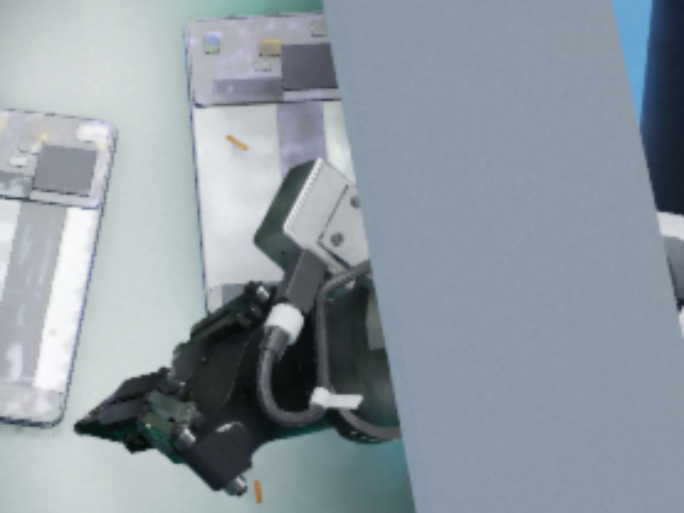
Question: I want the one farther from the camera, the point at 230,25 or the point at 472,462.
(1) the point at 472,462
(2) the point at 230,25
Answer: 2

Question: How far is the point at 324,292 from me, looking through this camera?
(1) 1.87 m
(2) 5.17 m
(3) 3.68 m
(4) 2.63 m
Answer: 4

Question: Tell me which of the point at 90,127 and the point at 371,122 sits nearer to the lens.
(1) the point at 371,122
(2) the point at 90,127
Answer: 1

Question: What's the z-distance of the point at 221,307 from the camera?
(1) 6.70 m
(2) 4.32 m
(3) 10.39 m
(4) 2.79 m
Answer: 4

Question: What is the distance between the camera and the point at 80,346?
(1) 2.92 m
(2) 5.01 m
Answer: 1

